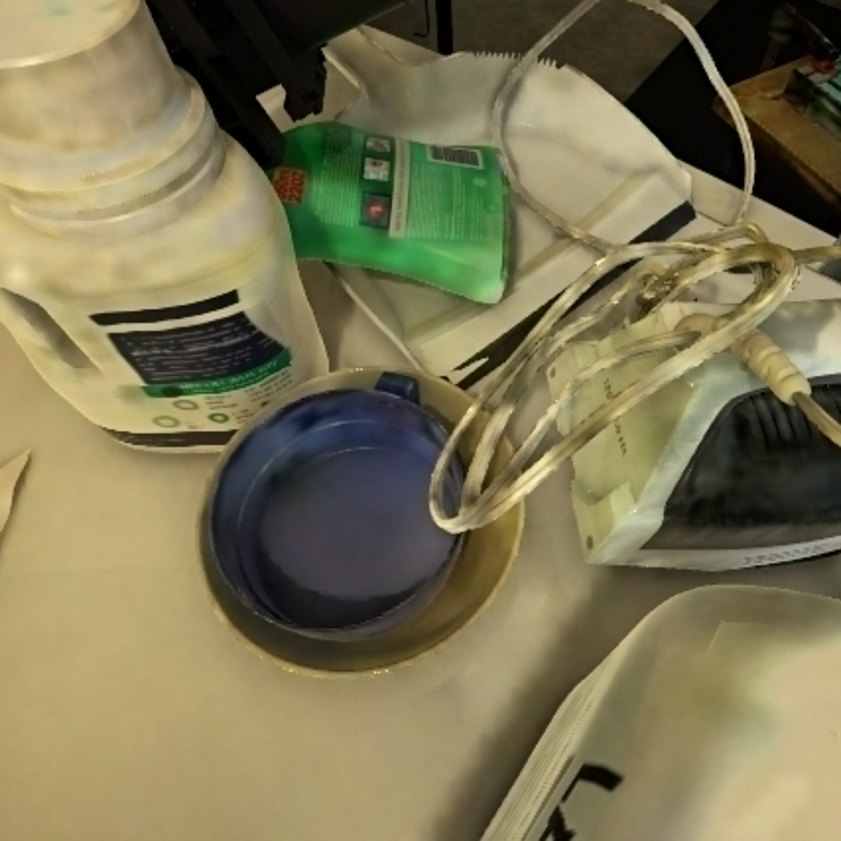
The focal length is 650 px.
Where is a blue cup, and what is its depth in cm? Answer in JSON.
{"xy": [280, 513], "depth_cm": 31.4}
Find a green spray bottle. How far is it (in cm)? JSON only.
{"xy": [418, 211], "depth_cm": 36.7}
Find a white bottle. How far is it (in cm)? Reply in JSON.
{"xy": [152, 381], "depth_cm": 28.4}
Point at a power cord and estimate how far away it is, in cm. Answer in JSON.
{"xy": [743, 227], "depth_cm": 29.2}
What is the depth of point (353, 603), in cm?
29.3
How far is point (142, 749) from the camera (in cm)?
27.8
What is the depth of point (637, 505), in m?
0.268
